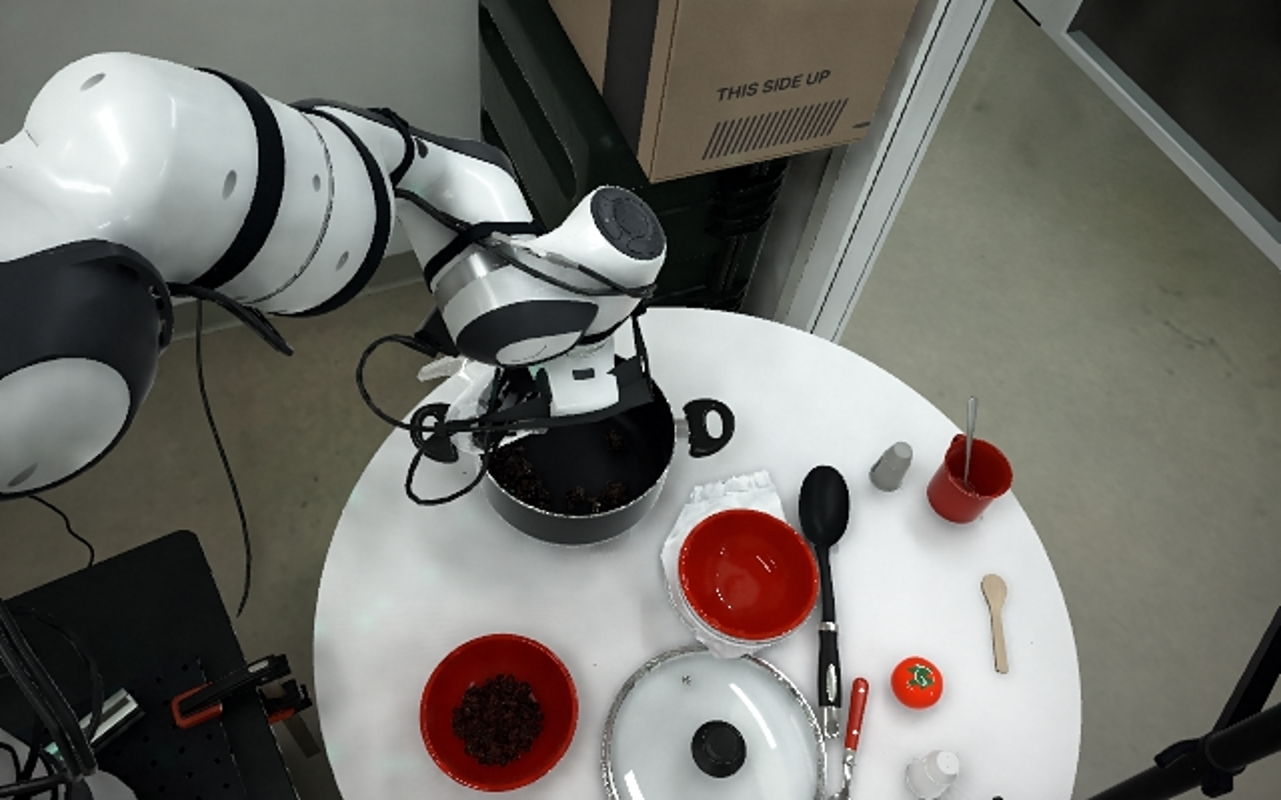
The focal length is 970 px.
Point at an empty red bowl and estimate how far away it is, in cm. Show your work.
Position in the image: (761, 597)
Opposite edges: (697, 524), (798, 624)
Size in pixels = sqrt((798 - 697)**2 + (624 - 524)**2) = 142 px
Actual size ~ 16.3 cm
Depth = focal length * actual size / size in pixels = 970 * 16.3 / 142 = 111.3 cm
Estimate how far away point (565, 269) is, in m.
0.72
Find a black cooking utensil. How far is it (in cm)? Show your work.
Position in the image: (829, 505)
Opposite edges: (824, 466), (824, 739)
Size in pixels = 739 - 466 = 273 px
Actual size ~ 34.0 cm
Depth = focal length * actual size / size in pixels = 970 * 34.0 / 273 = 120.8 cm
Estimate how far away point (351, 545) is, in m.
1.16
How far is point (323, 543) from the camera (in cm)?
190.4
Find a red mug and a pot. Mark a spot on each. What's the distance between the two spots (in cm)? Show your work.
Red mug: pixel (985, 473), depth ~ 126.8 cm
Pot: pixel (581, 467), depth ~ 124.8 cm
Difference across the image ~ 52.8 cm
Depth difference = 126.8 - 124.8 = 2.0 cm
Total distance = sqrt(difference across the image**2 + depth difference**2) = sqrt(52.8**2 + 2.0**2) = 52.8 cm
